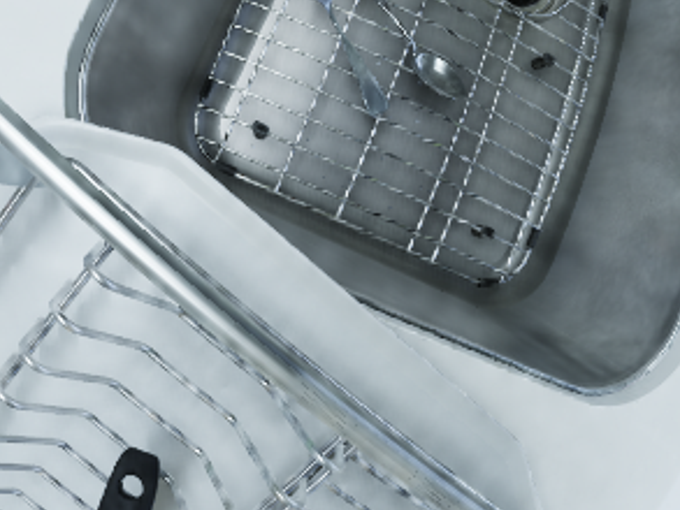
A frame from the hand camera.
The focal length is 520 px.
Input: What's the depth to point x=226, y=379?
Output: 0.247 metres
Input: Could you estimate how far the sink grid at pixel x=258, y=128 is from the camera?
Output: 0.443 metres
Input: Which is nearer in depth, point x=140, y=471 or point x=112, y=420?
Output: Point x=140, y=471
Input: Which one is more distant from the lens: point x=532, y=170 or point x=12, y=202?
Output: Point x=532, y=170
Input: Where along the depth axis is point x=514, y=457, counting from the camera?
Output: 0.278 metres
